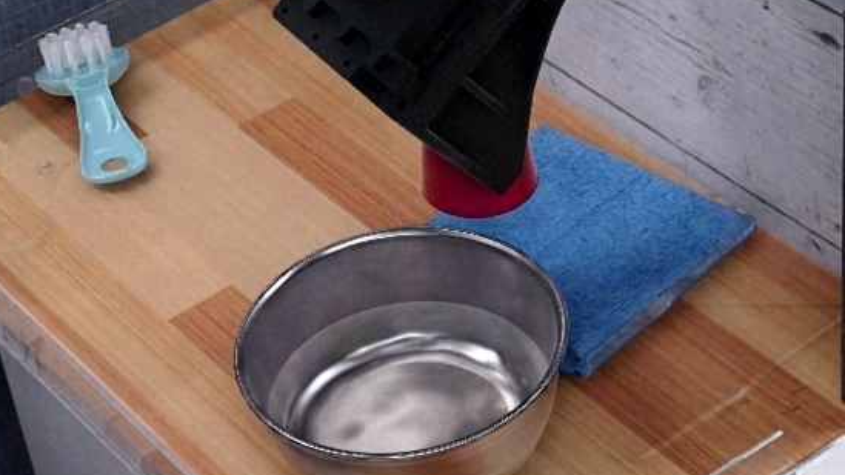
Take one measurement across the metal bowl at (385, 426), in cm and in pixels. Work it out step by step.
Actual size ~ 11.1 cm
Opposite edges: (234, 370), (558, 370)
Size in pixels = 558 - 234 = 324 px
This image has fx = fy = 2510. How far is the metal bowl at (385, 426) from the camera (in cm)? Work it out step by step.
Distance = focal length * actual size / size in pixels = 2510 * 11.1 / 324 = 86.0 cm
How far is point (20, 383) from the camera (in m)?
1.074
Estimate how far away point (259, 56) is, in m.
1.088
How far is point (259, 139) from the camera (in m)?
1.042
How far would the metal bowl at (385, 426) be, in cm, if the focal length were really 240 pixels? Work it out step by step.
Distance = focal length * actual size / size in pixels = 240 * 11.1 / 324 = 8.2 cm
